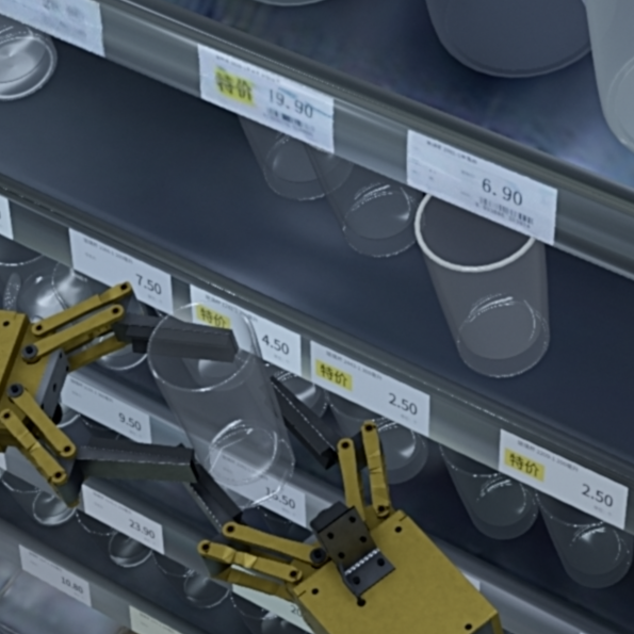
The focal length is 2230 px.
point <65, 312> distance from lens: 1.42 m
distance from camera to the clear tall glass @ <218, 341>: 1.37 m
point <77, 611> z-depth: 2.63 m
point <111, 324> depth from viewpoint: 1.42 m
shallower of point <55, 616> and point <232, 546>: point <232, 546>
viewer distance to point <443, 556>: 1.30 m
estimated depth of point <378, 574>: 1.30 m
